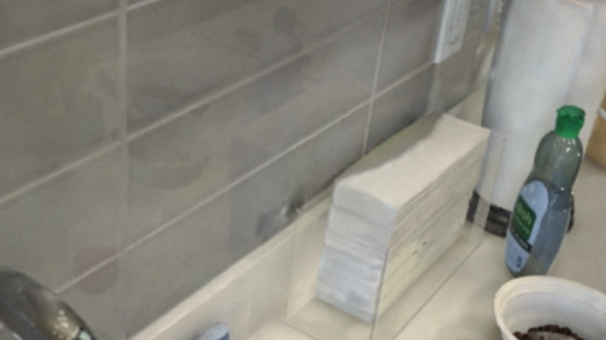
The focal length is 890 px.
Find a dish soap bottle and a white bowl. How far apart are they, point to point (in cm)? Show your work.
Dish soap bottle: pixel (547, 220), depth ≈ 102.9 cm
White bowl: pixel (513, 306), depth ≈ 100.9 cm
Difference in the image plane ≈ 10.7 cm
Depth difference = 102.9 − 100.9 = 2.0 cm
Distance = √(difference in the image plane² + depth difference²) = √(10.7² + 2.0²) = 10.9 cm
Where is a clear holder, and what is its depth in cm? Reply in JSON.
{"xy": [364, 299], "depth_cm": 91.2}
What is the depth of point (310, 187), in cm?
97.7
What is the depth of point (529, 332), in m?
1.012
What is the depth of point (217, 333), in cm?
85.7
